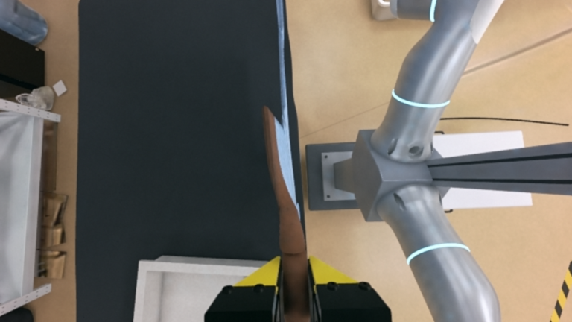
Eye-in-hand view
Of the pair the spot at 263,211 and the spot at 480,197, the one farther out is the spot at 480,197.
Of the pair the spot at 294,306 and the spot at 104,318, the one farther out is the spot at 104,318.
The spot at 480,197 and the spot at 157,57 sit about 127.3 cm from each other.
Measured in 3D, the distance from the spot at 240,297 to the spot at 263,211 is 54.1 cm.
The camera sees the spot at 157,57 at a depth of 63.9 cm.
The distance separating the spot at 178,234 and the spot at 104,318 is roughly 31.6 cm.
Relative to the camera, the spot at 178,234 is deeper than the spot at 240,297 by 53.0 cm.
